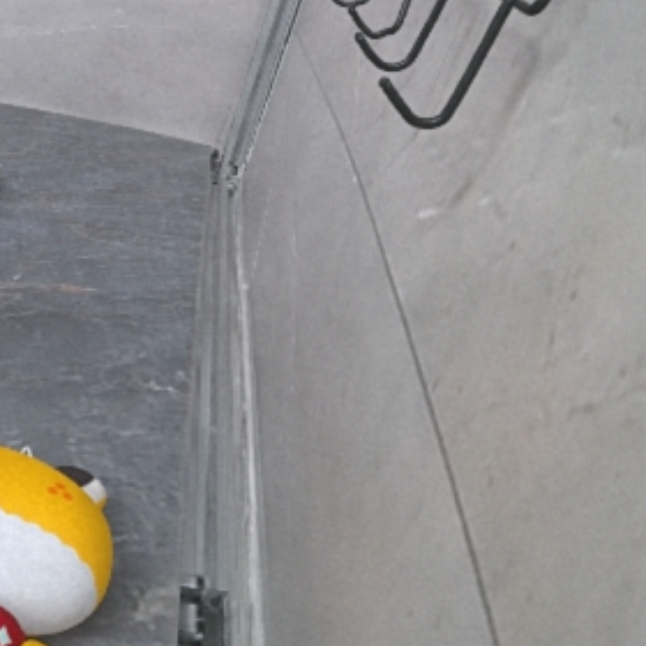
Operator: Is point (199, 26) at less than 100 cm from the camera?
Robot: yes
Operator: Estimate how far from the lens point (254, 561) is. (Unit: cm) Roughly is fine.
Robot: 43 cm
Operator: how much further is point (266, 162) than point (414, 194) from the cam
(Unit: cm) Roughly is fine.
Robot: 44 cm
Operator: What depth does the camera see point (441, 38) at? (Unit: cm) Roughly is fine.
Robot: 34 cm
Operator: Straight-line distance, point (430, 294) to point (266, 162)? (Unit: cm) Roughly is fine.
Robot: 52 cm
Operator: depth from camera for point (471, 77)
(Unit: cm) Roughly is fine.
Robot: 23 cm
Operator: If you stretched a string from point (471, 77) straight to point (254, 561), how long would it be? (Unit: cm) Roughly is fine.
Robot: 34 cm
